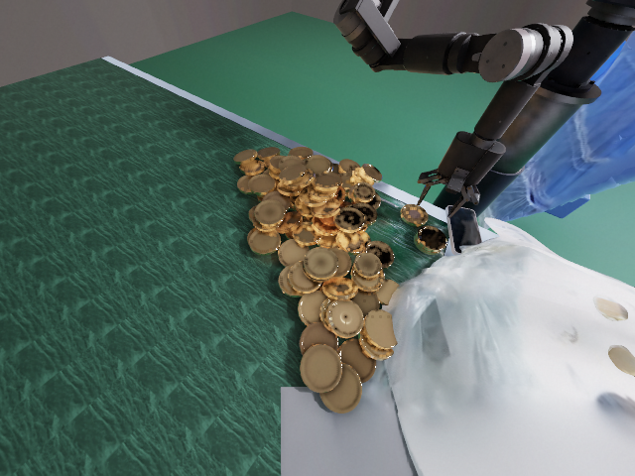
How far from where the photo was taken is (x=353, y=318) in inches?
17.72

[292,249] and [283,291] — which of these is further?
[292,249]

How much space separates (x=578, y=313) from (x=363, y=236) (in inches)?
16.63

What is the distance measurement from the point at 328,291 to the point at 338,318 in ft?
0.19

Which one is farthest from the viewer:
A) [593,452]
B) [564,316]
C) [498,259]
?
[498,259]

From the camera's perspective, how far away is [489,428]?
352 millimetres

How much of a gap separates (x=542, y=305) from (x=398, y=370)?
0.29m

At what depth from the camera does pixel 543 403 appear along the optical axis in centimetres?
35.4

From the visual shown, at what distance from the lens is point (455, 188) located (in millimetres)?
490

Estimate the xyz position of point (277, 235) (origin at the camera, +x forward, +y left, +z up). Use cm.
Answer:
(56.1, 9.6, 0.6)

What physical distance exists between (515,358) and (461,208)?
15.76 inches

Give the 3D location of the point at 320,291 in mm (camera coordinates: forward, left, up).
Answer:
(489, -7, -110)

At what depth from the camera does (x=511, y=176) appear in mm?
764

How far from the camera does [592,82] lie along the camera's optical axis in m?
0.58

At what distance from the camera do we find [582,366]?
0.38m

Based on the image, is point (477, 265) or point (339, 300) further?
point (477, 265)

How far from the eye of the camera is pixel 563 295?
1.485 feet
